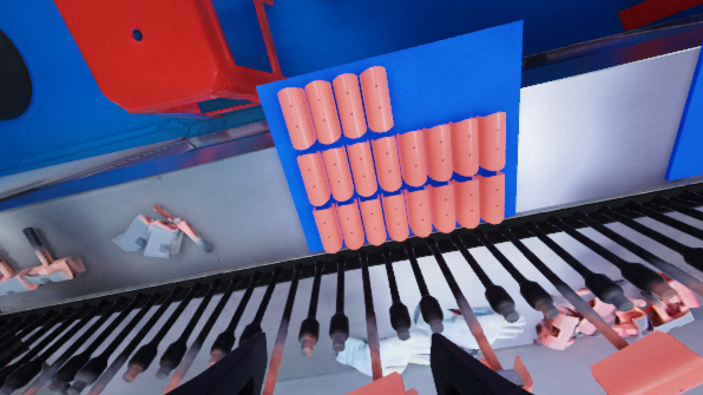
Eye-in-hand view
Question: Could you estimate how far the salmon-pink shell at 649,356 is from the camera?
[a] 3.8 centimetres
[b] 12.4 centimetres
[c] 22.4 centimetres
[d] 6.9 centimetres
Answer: [c]

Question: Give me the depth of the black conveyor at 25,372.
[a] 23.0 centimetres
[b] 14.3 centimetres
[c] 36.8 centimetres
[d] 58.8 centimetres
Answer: [c]

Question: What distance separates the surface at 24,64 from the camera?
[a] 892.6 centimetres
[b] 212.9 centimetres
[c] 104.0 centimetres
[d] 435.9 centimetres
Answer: [c]

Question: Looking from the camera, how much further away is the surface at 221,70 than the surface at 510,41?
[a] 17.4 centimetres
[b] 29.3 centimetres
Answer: [b]

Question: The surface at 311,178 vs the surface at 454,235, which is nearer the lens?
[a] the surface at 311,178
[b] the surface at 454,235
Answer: [a]

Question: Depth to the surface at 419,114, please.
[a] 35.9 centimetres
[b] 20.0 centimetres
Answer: [a]

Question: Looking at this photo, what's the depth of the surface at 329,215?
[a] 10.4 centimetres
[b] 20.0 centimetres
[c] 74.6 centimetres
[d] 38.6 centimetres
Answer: [d]

